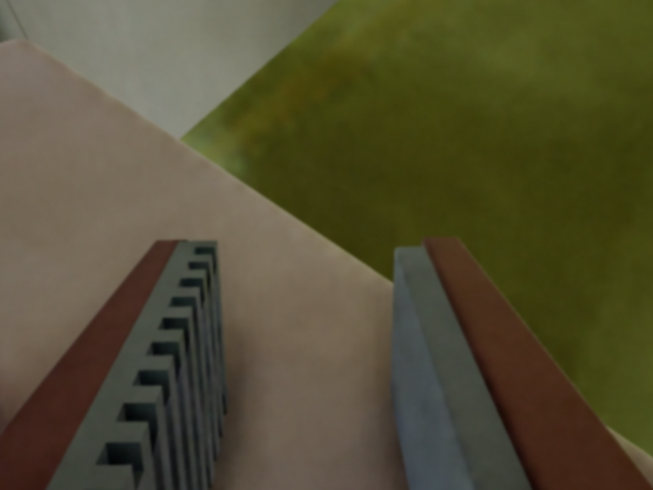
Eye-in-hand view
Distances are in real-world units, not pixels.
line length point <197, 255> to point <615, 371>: 123 millimetres
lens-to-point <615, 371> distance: 157 millimetres
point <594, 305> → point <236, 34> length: 253 millimetres
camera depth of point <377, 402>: 77 millimetres
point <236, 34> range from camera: 348 millimetres
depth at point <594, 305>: 152 millimetres
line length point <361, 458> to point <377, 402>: 8 millimetres
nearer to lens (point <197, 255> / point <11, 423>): point <11, 423>
